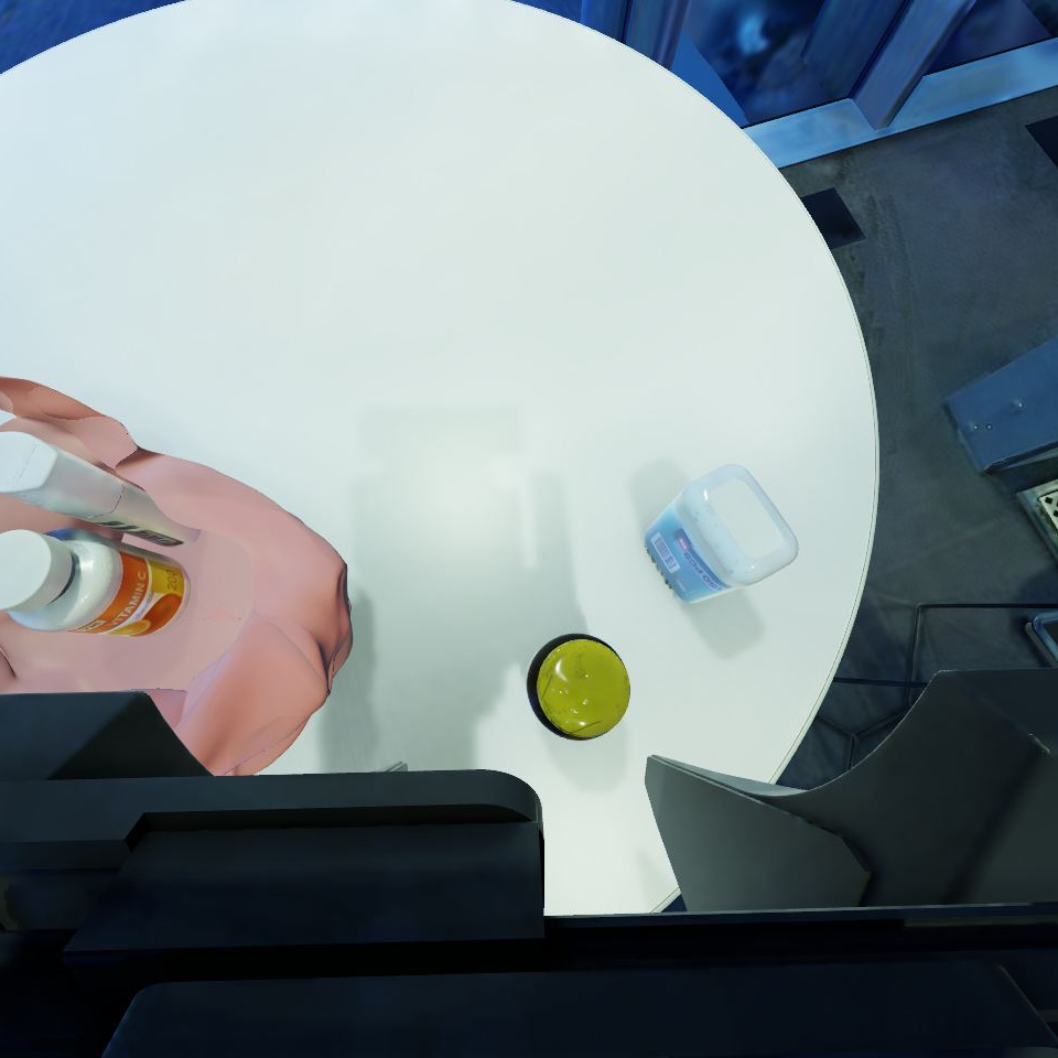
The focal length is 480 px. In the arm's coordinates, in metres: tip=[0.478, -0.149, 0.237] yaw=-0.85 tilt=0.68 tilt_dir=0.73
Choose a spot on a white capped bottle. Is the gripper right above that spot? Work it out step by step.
White capped bottle: at (114, 587)
Spot straight below the gripper: (523, 716)
Gap right in the image ≈ -0.220 m
Gap up in the image ≈ 0.076 m
Image right, in the arm's axes = (cos(yaw), sin(yaw)) = (cos(-0.85), sin(-0.85)) = (0.660, -0.751)
Image up, in the arm's axes = (-sin(yaw), cos(yaw)) = (0.751, 0.660)
Move = gap right * image right + gap up * image up = -0.220 * (0.660, -0.751) + 0.076 * (0.751, 0.660) = (-0.088, 0.215) m
New position = tip + move = (0.478, -0.149) + (-0.088, 0.215) = (0.390, 0.066) m
Length of the move = sqrt((-0.088)^2 + 0.215^2) = 0.232 m
Lined up (within 0.02 m)? 0.232 >= 0.02, so no
